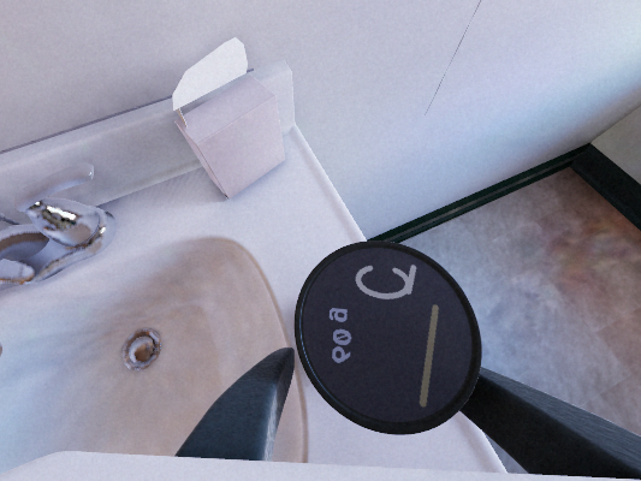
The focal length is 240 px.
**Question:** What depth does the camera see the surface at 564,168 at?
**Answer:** About 1343 millimeters

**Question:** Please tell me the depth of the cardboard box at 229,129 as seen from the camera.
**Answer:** About 195 millimeters

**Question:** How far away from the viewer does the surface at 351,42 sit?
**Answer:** About 276 millimeters

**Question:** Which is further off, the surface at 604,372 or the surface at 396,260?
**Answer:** The surface at 604,372

